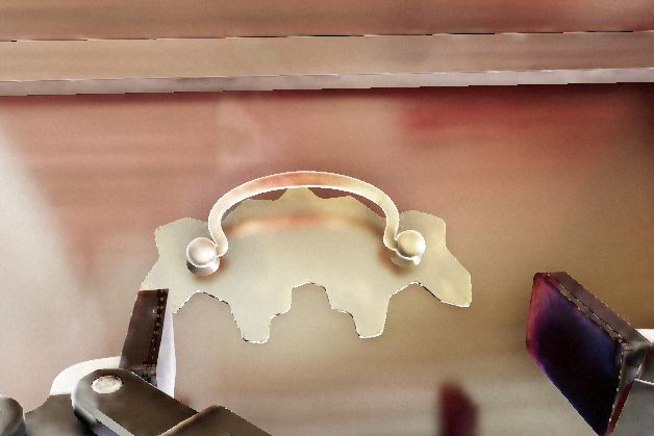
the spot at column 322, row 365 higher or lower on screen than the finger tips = lower
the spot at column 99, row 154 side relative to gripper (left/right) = left
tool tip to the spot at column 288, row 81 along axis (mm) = 85
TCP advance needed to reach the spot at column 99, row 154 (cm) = 6.7
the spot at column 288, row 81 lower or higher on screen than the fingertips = higher
